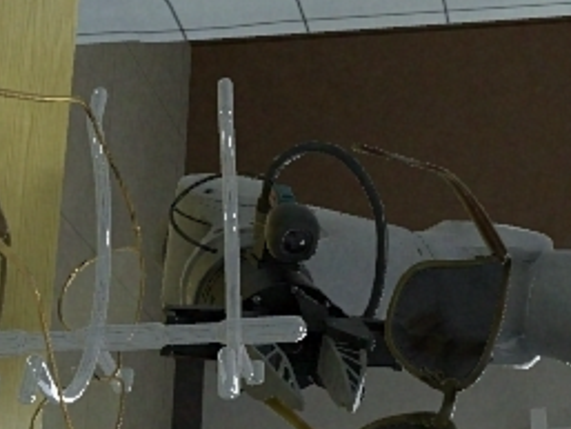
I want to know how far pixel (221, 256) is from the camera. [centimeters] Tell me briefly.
Somewhere near 94.6 centimeters.
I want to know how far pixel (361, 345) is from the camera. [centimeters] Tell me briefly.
Somewhere near 86.6 centimeters.
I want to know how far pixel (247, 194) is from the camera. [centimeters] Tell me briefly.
Somewhere near 101.5 centimeters.
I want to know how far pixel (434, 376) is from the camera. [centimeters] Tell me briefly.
Somewhere near 70.5 centimeters.
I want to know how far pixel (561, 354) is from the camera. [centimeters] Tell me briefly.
Somewhere near 119.7 centimeters.
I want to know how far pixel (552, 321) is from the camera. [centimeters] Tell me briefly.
Somewhere near 118.4 centimeters.
